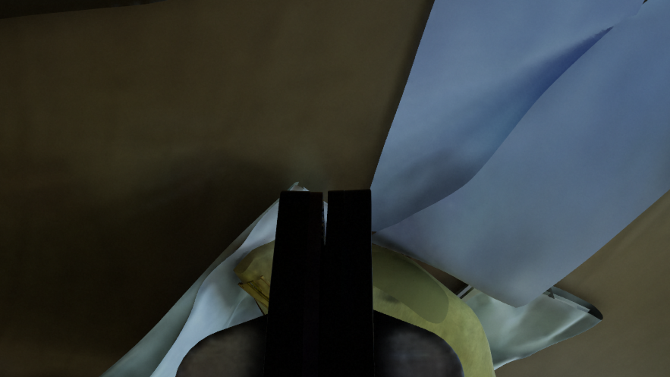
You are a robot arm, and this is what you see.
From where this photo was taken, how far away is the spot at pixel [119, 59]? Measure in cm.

Approx. 26.0 cm

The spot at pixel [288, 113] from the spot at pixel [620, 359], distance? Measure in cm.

Approx. 29.7 cm

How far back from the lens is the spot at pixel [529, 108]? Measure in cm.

Approx. 28.5 cm

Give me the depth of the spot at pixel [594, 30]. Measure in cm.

Approx. 25.9 cm

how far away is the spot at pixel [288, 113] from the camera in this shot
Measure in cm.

Approx. 28.3 cm

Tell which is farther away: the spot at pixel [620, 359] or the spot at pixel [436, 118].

The spot at pixel [620, 359]

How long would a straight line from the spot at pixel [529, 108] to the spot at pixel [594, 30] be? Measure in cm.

Approx. 4.1 cm

